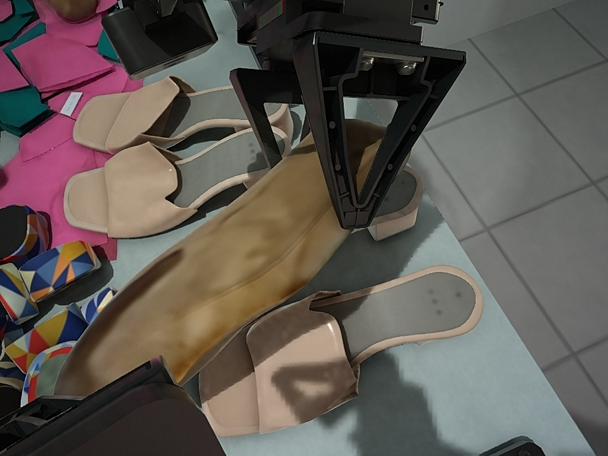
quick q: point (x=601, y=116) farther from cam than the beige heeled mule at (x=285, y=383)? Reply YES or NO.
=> YES
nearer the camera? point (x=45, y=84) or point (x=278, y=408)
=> point (x=278, y=408)
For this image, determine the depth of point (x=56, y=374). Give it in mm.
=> 285 millimeters
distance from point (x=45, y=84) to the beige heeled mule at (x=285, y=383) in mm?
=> 434 millimeters
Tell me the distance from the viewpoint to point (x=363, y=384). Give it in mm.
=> 332 millimeters
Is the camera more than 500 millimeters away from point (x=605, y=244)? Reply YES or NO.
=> YES
